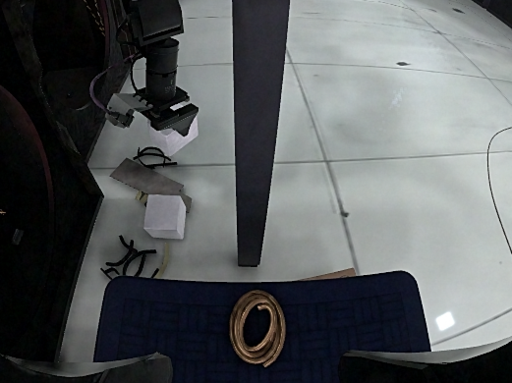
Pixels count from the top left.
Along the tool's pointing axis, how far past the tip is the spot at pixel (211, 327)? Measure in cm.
About 8.2 cm along the axis.
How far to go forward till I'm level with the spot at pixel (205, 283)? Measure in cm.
That'd be 10.9 cm.
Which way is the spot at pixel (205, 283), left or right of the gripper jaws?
For the spot at pixel (205, 283), it's left.
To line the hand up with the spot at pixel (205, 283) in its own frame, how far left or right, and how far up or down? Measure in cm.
Go 3.1 cm to the left and 4.0 cm down.
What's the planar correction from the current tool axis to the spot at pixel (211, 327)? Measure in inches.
To center the spot at pixel (211, 327) on the tool axis, the gripper moves 1.0 in to the left and 2.4 in down.
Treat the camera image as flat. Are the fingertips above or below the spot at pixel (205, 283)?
In the camera image, the fingertips are below the spot at pixel (205, 283).
